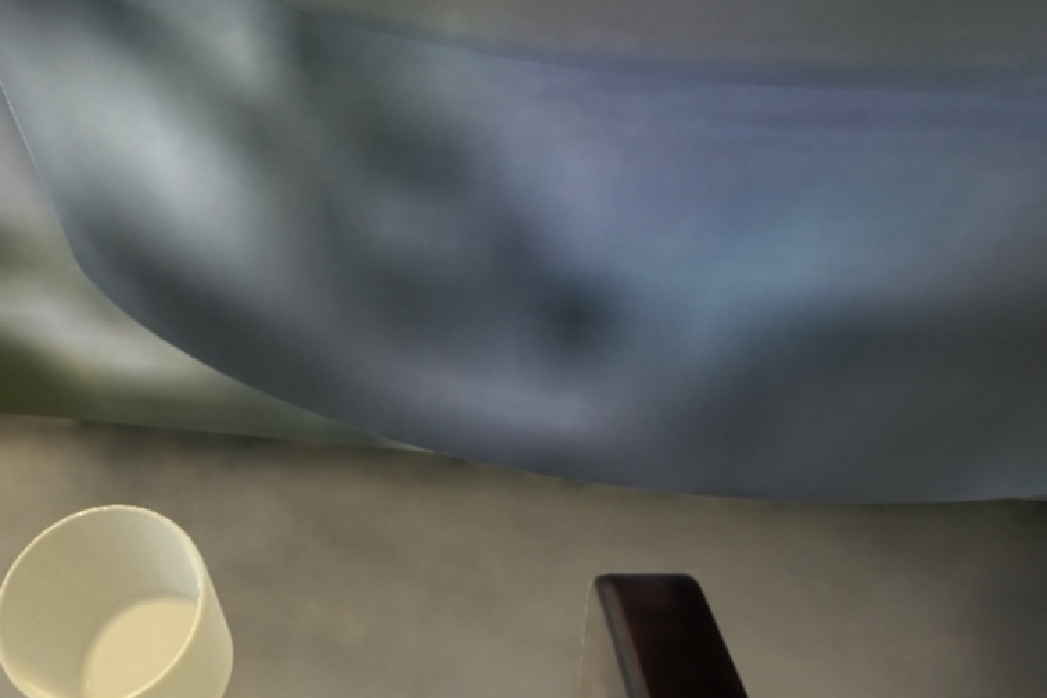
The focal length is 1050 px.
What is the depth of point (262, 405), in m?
0.21
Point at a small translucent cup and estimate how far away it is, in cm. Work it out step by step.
Position in the image: (113, 607)
Edges: (11, 569), (231, 671)
Apparent span = sqrt((231 - 11)**2 + (671 - 569)**2) = 242 px
Physical span ~ 4.8 cm
Distance = focal length * physical span / apparent span = 1050 * 4.8 / 242 = 20.8 cm
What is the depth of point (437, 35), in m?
0.10
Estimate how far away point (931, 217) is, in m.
0.10
